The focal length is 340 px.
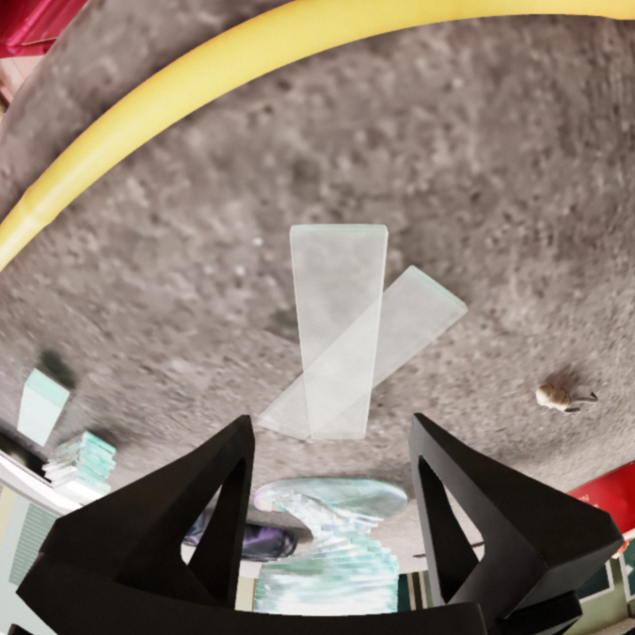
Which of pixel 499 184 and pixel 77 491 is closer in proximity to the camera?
pixel 499 184

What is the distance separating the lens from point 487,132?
79 mm

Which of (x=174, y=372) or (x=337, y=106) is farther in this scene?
(x=174, y=372)

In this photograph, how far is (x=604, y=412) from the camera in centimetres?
18.1

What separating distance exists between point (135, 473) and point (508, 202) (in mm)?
345

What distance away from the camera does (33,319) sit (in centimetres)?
13.6

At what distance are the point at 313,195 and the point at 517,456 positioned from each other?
0.810 feet

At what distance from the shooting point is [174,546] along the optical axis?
0.051 m

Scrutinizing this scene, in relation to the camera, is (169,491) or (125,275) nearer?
(169,491)

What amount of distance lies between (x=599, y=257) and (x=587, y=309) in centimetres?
2.9

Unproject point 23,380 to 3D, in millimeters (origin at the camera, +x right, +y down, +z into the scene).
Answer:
(-214, 44, 178)

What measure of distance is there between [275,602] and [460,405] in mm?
220

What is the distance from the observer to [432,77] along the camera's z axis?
0.232 ft

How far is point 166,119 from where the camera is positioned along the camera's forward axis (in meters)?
0.070

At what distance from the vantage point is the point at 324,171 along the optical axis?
3.60 inches

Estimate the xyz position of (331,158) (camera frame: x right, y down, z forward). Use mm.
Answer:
(4, -45, 89)

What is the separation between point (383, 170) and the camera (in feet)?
0.296
